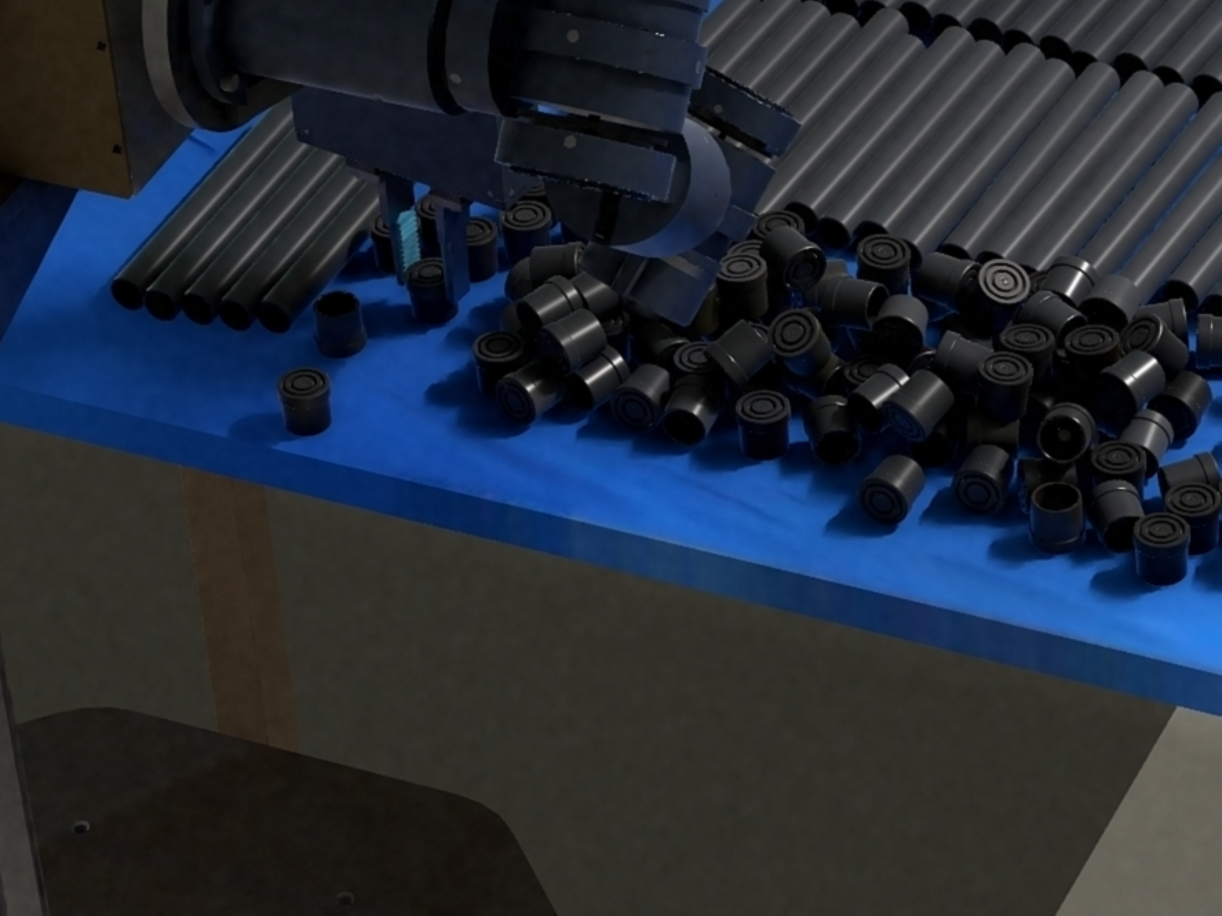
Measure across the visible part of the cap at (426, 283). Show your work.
True size ≈ 4.2 cm
Endpoints: (419, 260), (440, 323)
Size in pixels = sqrt((440 - 419)^2 + (323 - 260)^2) = 66 px
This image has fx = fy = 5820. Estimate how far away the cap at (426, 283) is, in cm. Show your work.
Distance from the camera = focal length * true size / size in pixels = 5820 * 4.2 / 66 = 370.4 cm
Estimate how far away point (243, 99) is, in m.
3.147
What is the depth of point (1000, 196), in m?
3.652
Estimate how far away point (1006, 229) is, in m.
3.622
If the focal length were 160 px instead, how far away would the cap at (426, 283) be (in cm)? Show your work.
Distance from the camera = focal length * true size / size in pixels = 160 * 4.2 / 66 = 10.2 cm
